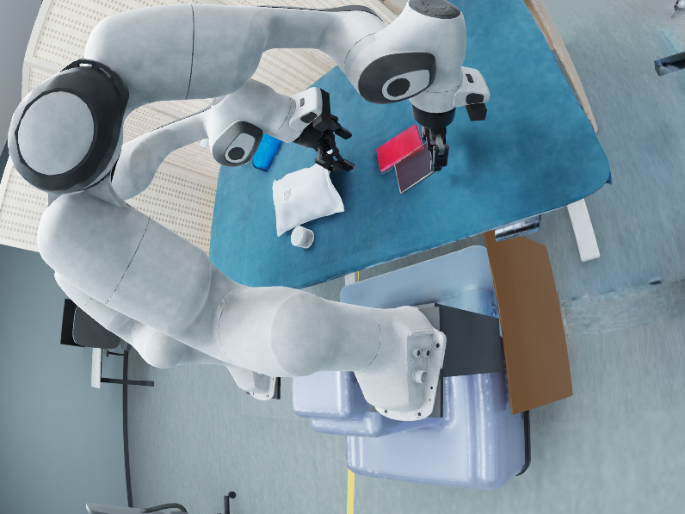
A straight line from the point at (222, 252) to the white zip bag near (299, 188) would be 24 inches long.
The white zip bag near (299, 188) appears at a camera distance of 36 inches.
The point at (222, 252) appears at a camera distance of 54 inches.
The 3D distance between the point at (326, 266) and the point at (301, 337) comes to 22 inches.
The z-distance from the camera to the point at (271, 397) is 38 inches.
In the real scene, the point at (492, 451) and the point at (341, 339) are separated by 26 inches, point to point.
